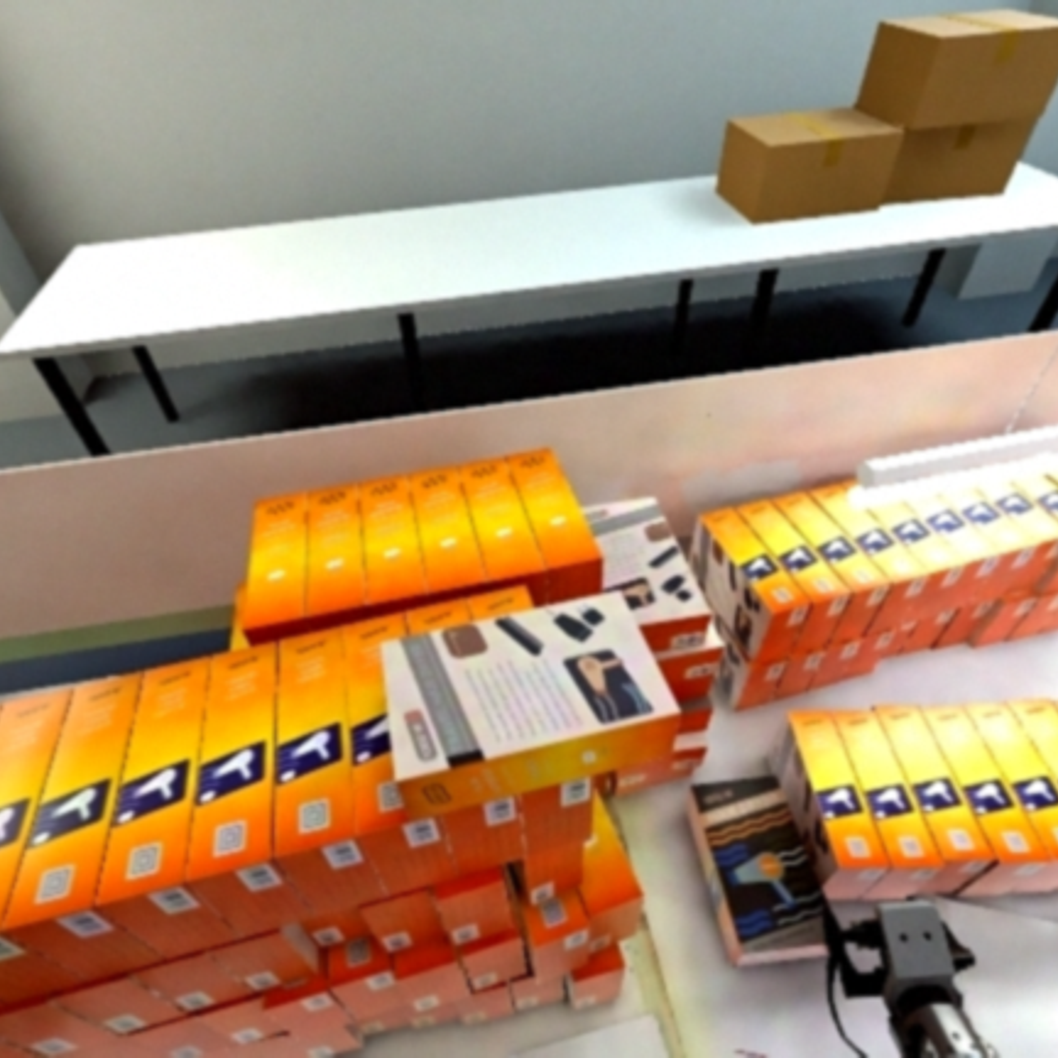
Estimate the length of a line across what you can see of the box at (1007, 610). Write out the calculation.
Real size ≈ 11.7 cm
Opposite edges: (976, 648), (1024, 590)
Apparent size = √((1024 − 976)² + (648 − 590)²) = 75 px
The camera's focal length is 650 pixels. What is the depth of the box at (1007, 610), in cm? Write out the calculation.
Depth = focal length × real size ÷ apparent size = 650 × 11.7 ÷ 75 = 101.4 cm
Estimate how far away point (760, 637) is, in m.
0.846
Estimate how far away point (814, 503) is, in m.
0.935
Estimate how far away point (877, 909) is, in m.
0.592
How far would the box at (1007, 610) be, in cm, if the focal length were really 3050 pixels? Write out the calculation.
Depth = focal length × real size ÷ apparent size = 3050 × 11.7 ÷ 75 = 475.8 cm
